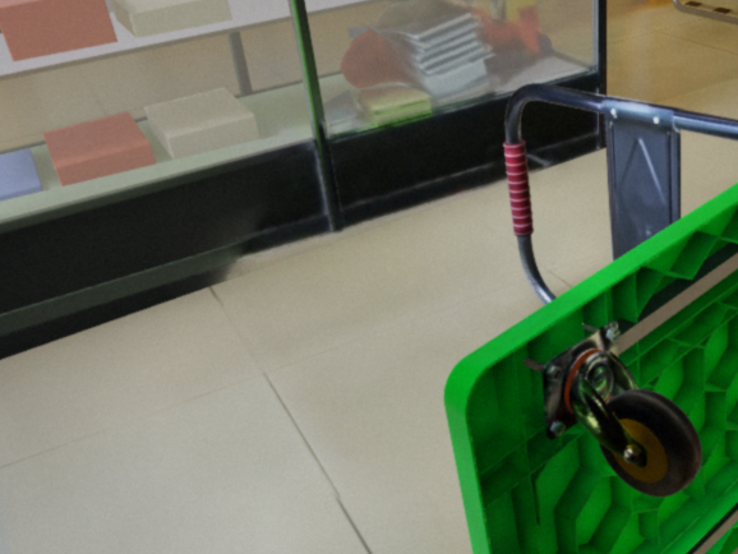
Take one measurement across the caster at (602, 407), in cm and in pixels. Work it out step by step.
True size ≈ 14.7 cm
Edges: (561, 352), (668, 495)
Size in the image = √((668 - 561)² + (495 - 352)²) = 179 px
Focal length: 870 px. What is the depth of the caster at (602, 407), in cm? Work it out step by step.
Depth = focal length × true size / size in the image = 870 × 14.7 / 179 = 71.4 cm
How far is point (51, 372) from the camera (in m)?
1.64
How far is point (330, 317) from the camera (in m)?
1.69
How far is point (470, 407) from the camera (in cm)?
70.8
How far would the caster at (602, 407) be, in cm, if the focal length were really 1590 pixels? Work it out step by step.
Depth = focal length × true size / size in the image = 1590 × 14.7 / 179 = 130.6 cm
